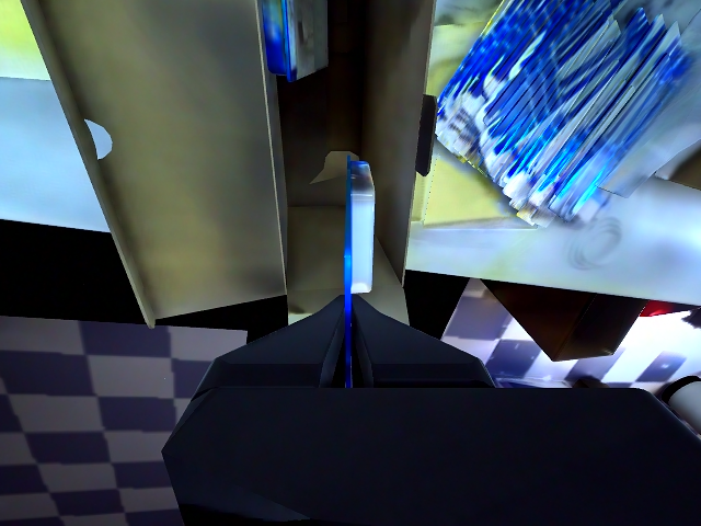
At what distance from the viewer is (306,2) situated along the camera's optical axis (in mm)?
210

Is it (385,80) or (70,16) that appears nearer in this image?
(70,16)

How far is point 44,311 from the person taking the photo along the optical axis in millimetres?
1133

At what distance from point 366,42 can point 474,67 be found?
0.344 ft

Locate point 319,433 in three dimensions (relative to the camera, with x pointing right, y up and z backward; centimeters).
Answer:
(-0.4, -2.3, -4.4)

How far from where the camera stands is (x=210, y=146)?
16.8 centimetres

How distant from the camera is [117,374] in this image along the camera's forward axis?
132.4 centimetres

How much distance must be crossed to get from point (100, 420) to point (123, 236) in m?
1.734

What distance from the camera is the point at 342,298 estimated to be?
0.381ft

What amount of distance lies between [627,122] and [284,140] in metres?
0.387

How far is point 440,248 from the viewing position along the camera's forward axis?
0.436m

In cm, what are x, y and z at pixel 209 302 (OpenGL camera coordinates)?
(-9.0, -2.5, -21.1)

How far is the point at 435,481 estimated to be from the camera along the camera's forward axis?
40mm

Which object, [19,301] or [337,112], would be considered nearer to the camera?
[337,112]

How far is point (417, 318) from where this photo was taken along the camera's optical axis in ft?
4.796

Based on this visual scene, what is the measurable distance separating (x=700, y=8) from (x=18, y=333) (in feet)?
5.916

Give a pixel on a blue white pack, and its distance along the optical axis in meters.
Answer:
[363, 269], 0.179 meters

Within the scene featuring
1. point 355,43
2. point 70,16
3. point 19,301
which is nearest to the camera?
point 70,16
